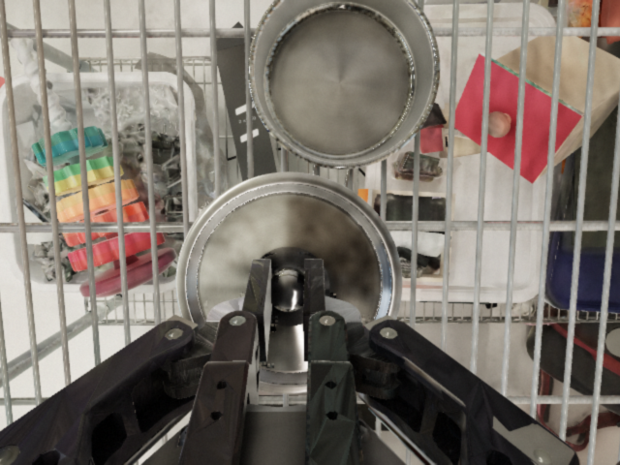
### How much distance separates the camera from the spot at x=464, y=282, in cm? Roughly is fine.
69

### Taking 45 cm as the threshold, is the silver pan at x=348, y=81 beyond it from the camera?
No

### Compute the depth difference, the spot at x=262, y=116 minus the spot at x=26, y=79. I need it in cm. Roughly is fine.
-44

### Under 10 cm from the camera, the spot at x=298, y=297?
No

